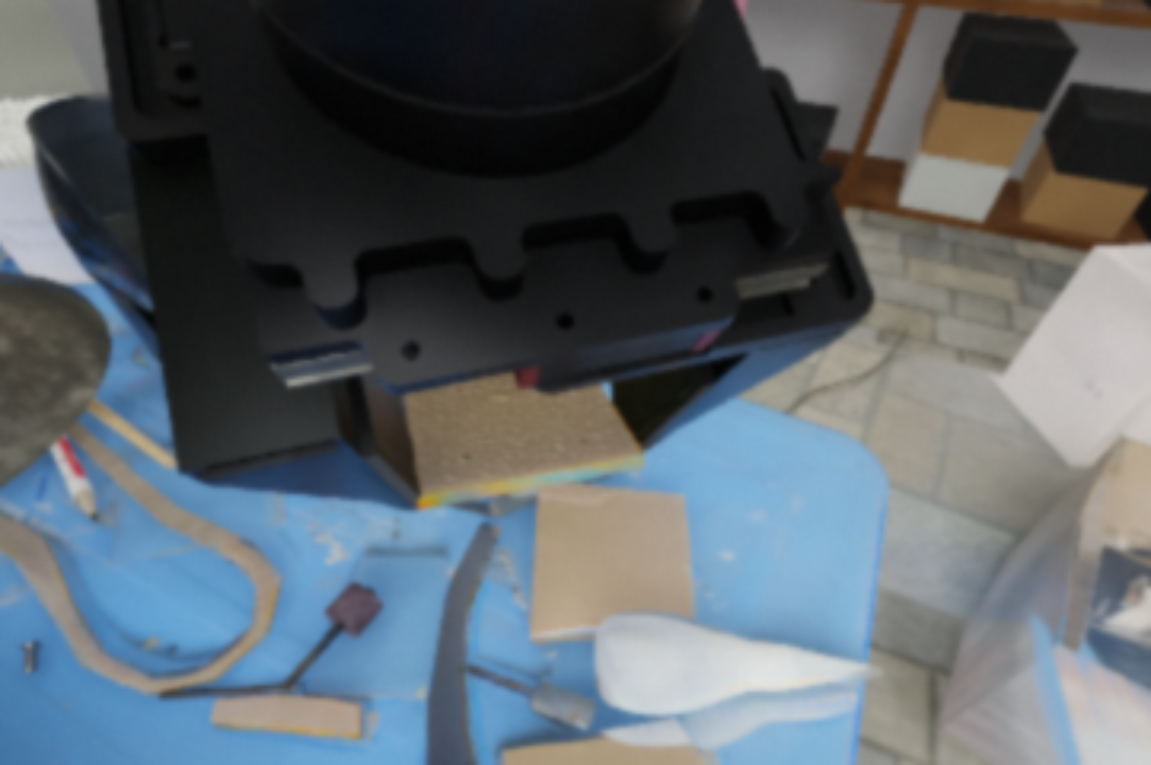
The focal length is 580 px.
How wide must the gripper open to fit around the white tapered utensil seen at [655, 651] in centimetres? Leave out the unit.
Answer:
2.4
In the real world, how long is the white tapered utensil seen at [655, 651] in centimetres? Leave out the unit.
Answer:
7.8
